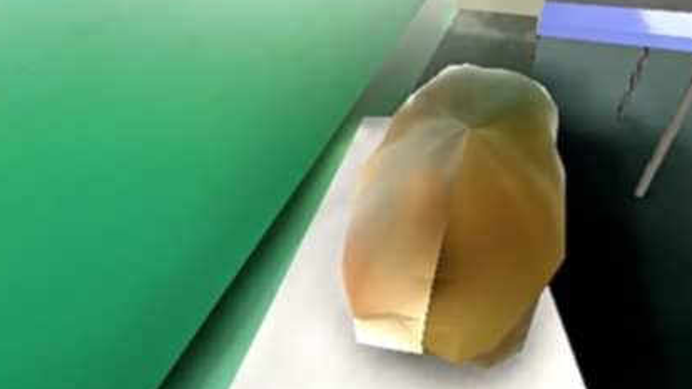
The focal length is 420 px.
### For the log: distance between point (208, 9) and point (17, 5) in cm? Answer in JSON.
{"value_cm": 11.4}

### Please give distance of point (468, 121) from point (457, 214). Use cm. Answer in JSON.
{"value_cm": 2.8}

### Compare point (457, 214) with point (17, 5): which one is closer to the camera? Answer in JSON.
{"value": "point (457, 214)"}

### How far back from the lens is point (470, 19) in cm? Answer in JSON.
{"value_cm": 19.8}

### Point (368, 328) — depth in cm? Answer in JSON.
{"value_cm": 7.6}

